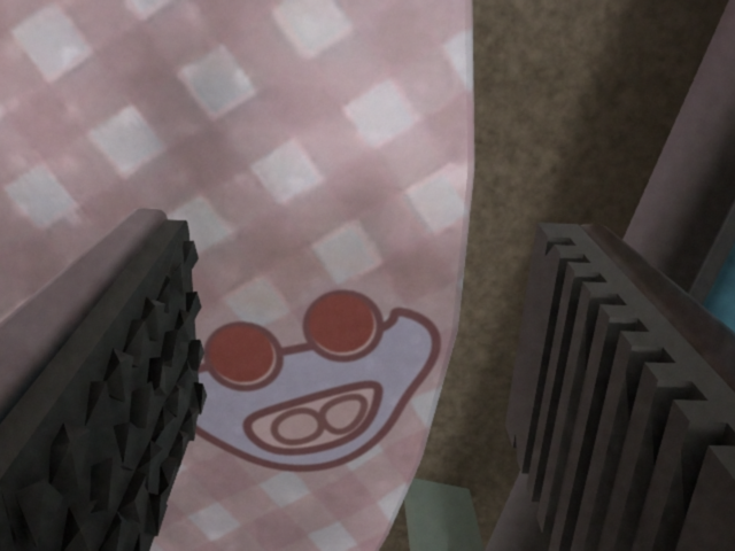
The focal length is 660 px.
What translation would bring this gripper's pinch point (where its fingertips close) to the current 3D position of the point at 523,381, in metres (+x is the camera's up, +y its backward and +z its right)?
(-0.006, 0.001, 0.016)

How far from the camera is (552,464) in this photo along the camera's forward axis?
5.7 centimetres

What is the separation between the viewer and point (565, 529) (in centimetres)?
5.4

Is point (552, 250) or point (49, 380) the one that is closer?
point (49, 380)

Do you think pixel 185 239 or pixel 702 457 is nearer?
pixel 702 457

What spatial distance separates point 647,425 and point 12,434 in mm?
35

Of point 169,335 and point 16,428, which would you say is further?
point 169,335

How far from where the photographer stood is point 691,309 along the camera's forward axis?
0.05 metres

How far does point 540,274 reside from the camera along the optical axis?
2.48 inches

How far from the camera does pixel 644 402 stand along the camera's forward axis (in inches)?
1.59

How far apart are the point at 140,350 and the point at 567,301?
34 millimetres

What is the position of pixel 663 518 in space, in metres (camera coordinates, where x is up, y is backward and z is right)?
(-0.014, -0.038, 0.017)

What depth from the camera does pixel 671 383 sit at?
0.128 feet

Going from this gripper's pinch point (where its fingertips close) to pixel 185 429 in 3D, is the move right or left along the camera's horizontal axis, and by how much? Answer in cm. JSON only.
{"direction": "left", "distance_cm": 1.8}

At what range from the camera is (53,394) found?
0.118ft

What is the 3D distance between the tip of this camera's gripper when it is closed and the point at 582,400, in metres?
0.03

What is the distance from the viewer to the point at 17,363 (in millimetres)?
37

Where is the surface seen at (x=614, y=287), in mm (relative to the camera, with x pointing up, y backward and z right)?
(-1, -51, 19)

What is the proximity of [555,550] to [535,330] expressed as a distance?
0.02m

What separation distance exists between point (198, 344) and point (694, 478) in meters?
0.05

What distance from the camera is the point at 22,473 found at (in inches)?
1.26

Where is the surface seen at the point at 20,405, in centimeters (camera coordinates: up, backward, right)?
(-0.7, -3.5, -1.9)
